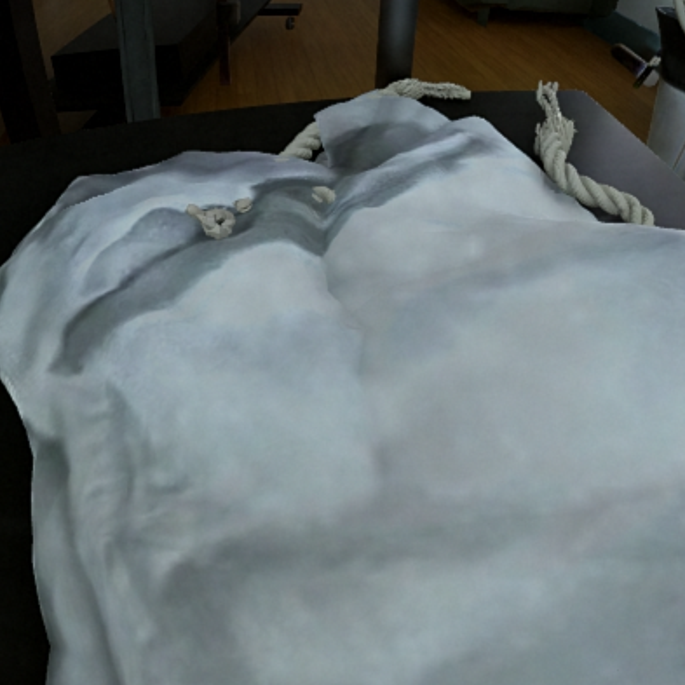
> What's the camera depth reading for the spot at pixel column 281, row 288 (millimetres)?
~132mm
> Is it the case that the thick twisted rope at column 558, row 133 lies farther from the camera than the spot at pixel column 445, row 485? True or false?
True
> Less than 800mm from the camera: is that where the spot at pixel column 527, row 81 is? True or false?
False
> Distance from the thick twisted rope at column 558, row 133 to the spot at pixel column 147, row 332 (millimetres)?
~219mm
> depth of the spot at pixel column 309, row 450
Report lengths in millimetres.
~91mm
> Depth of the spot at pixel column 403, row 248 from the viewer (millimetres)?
~139mm
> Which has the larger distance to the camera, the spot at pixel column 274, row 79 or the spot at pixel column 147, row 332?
The spot at pixel column 274, row 79
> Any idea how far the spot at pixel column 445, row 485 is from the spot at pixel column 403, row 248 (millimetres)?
~82mm
